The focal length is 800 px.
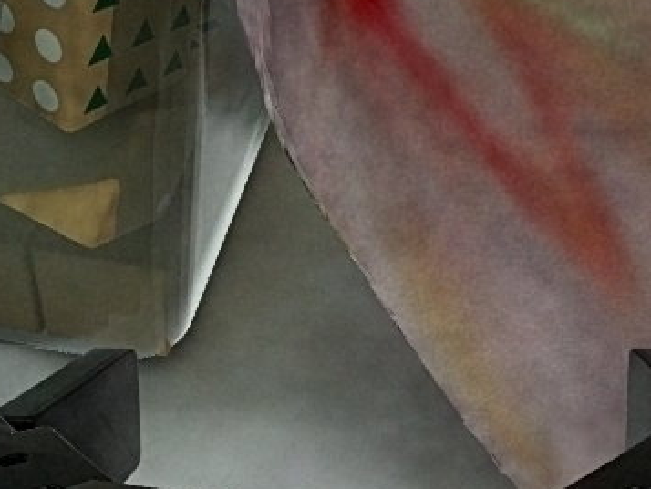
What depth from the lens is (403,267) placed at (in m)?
0.244

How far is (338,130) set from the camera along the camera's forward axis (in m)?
0.226

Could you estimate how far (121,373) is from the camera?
13.8 cm

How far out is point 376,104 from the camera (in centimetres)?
22.3

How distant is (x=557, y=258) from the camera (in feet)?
0.800

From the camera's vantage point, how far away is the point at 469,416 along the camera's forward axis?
27.1 cm

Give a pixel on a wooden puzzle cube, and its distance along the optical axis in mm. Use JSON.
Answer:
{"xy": [72, 20], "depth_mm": 229}

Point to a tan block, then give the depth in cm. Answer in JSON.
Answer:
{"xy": [81, 219], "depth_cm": 29.1}

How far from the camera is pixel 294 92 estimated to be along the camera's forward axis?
220mm

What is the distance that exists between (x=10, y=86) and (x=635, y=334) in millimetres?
215

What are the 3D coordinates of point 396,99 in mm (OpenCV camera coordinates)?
(20, -41, 222)

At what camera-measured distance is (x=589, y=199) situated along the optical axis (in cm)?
23.1

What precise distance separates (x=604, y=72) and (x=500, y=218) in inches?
2.14

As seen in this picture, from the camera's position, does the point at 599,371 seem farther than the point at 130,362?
Yes

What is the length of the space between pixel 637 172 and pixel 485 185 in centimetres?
4.4

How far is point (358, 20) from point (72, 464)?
0.527 feet

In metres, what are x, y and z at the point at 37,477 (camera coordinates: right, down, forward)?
(-0.025, 0.020, 0.074)
